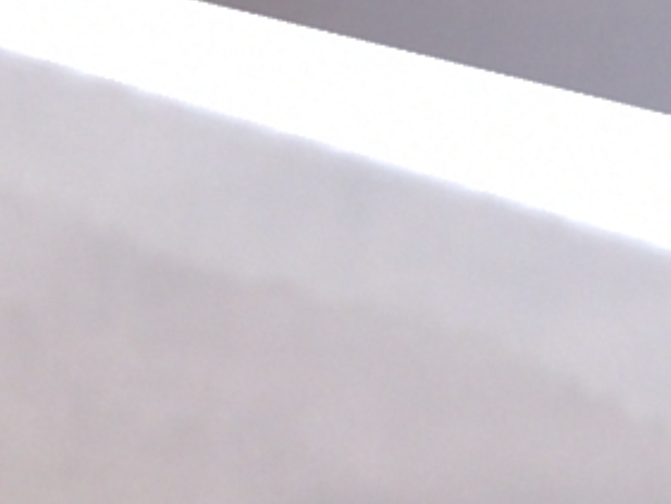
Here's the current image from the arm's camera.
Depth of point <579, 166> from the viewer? 13.8 cm.
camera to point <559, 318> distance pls 10.2 cm.
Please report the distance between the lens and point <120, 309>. 11.1 cm.
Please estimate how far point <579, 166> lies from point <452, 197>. 4.8 cm.
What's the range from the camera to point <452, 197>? 9.8 cm.
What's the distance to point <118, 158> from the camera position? 10.2 cm.
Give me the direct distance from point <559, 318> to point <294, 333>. 3.5 cm.
